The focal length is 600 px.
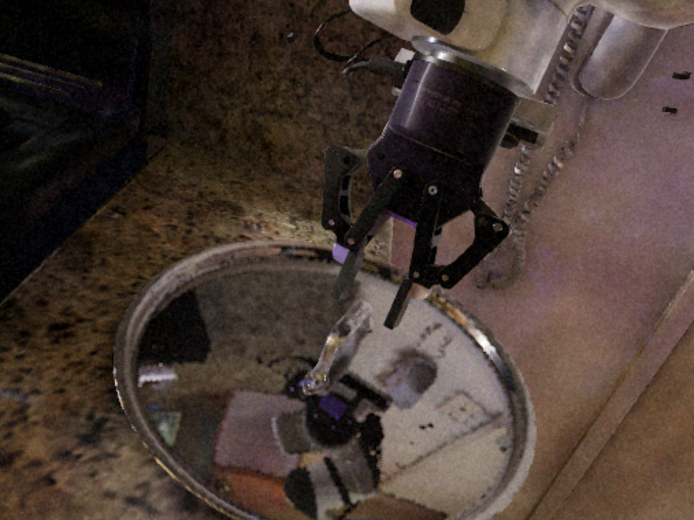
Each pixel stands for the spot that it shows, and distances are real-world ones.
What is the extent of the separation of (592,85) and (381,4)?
0.366 meters

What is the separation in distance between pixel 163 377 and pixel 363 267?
0.240m

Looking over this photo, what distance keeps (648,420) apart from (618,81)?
56.4 centimetres

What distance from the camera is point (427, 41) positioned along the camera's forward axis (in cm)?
36.0

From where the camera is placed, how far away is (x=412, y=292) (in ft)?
1.330

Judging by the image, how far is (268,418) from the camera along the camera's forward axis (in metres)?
0.385

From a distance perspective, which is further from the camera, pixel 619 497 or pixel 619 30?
pixel 619 497

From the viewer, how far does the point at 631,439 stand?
0.929m

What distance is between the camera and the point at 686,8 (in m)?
0.300

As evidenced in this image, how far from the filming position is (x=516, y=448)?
430mm

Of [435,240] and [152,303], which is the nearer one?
[435,240]

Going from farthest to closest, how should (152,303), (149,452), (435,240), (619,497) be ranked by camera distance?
(619,497) > (152,303) > (435,240) > (149,452)

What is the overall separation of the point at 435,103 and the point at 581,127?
357mm

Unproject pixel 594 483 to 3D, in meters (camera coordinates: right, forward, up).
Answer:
(0.414, 0.986, -0.374)

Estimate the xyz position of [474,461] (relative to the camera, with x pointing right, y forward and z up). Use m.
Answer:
(0.088, 0.408, -0.139)

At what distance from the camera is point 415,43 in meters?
0.381

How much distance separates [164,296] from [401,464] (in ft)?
0.742

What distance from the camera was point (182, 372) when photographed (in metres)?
0.405

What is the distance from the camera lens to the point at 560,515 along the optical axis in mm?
1032

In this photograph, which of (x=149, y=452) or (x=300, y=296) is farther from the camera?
(x=300, y=296)

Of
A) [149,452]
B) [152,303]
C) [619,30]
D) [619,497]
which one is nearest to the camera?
[149,452]

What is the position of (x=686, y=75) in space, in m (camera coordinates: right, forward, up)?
(0.263, 0.454, 0.143)

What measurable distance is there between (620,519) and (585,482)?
119 millimetres
